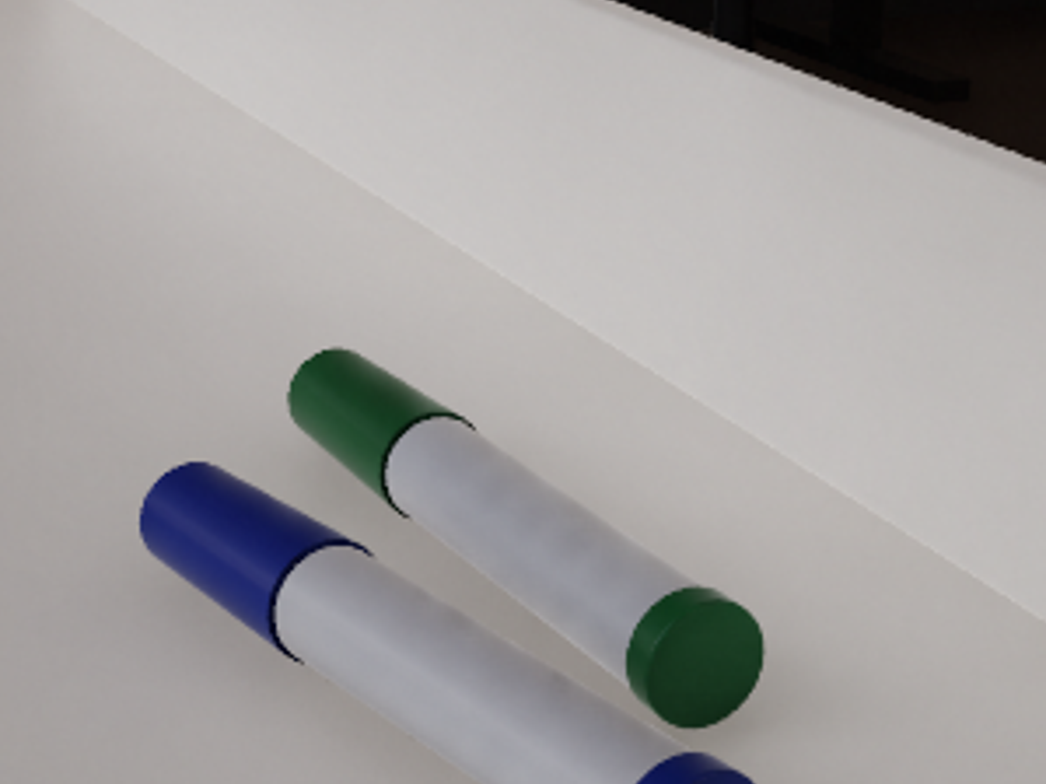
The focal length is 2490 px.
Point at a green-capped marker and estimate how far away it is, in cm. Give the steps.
Location: (432, 481)
Opposite edges: (539, 619), (605, 521)
Apparent size = sqrt((605 - 539)^2 + (619 - 521)^2) = 118 px
Real size: about 1.7 cm
Depth = focal length * real size / apparent size = 2490 * 1.7 / 118 = 35.9 cm
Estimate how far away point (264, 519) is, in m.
0.362
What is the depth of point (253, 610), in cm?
35.4
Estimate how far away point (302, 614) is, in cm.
34.5
